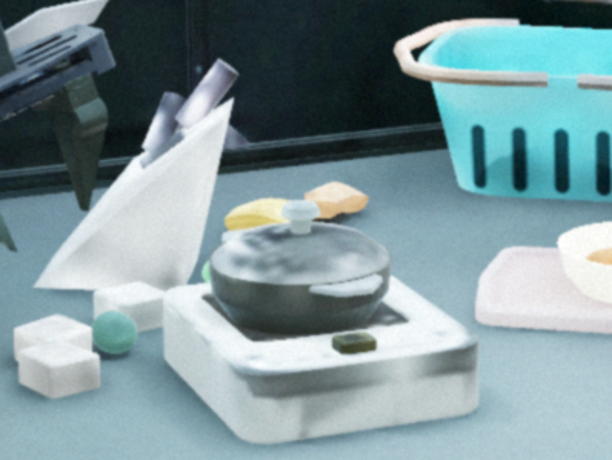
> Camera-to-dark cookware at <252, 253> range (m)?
1.57
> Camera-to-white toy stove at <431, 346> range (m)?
1.54
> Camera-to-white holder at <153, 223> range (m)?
1.78
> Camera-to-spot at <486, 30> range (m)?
2.15
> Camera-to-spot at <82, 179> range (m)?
1.59
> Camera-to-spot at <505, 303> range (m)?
1.73
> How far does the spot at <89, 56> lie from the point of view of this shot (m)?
1.57
